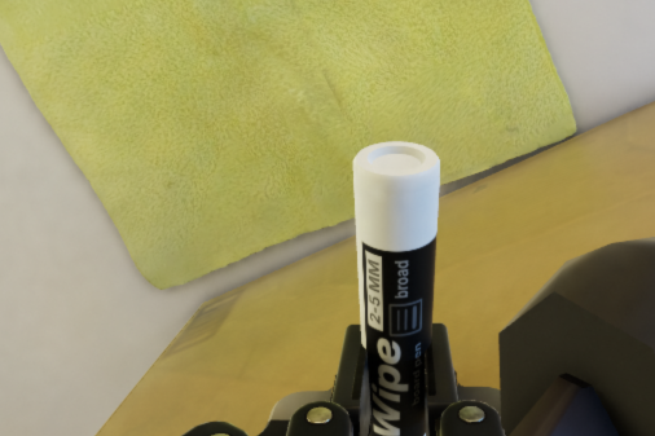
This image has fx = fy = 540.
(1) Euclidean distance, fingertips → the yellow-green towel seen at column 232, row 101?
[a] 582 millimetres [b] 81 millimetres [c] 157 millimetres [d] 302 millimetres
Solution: d
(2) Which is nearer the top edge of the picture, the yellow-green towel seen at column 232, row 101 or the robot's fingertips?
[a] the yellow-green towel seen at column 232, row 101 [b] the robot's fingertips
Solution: a
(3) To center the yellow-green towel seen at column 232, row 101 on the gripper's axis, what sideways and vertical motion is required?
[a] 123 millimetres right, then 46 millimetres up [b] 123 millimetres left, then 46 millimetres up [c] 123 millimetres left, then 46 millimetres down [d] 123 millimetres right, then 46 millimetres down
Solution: b
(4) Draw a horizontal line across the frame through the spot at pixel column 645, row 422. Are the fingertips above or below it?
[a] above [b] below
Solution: a
